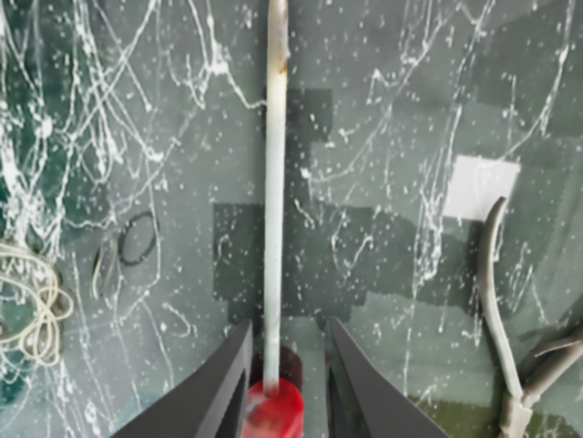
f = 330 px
The image puts the spot at column 260, row 317 at a depth of 11.6 centimeters.
The image puts the thin coiled strand at column 37, row 320 at a depth of 11.7 centimeters.
The image puts the red handled screwdriver at column 271, row 405 at a depth of 10.9 centimeters.
The image puts the pliers at column 516, row 410 at a depth of 11.8 centimeters.
The image puts the spot at column 296, row 379 at a depth of 12.3 centimeters.
The image puts the spot at column 296, row 86 at a depth of 9.5 centimeters.
